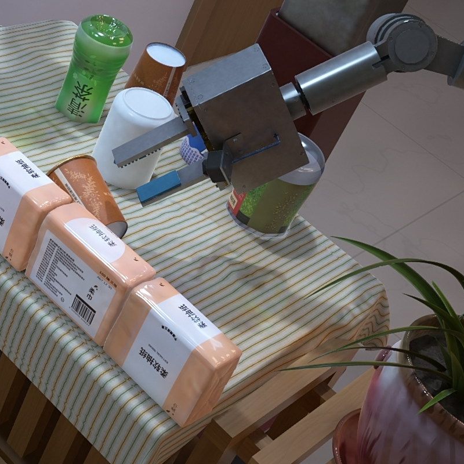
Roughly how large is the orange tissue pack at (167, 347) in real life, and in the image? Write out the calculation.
Actual span ≈ 12.3 cm
Edges: (123, 306), (220, 396)
Span in the image = √((220 − 123)² + (396 − 306)²) = 132 px
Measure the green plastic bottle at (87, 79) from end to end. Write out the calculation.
Actual span ≈ 13.3 cm
Edges: (71, 120), (113, 17)
Span in the image = √((113 − 71)² + (120 − 17)²) = 111 px
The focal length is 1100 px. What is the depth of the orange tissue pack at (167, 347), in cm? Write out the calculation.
Depth = focal length × actual span ÷ span in the image = 1100 × 12.3 ÷ 132 = 102.5 cm
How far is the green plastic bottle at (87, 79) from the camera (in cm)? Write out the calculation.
Depth = focal length × actual span ÷ span in the image = 1100 × 13.3 ÷ 111 = 131.8 cm
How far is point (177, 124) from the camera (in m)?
1.103
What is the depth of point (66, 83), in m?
1.329
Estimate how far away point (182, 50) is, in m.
2.994
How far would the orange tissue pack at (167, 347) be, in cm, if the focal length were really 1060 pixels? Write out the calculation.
Depth = focal length × actual span ÷ span in the image = 1060 × 12.3 ÷ 132 = 98.8 cm
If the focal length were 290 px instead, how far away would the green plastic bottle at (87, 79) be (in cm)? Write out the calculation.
Depth = focal length × actual span ÷ span in the image = 290 × 13.3 ÷ 111 = 34.7 cm
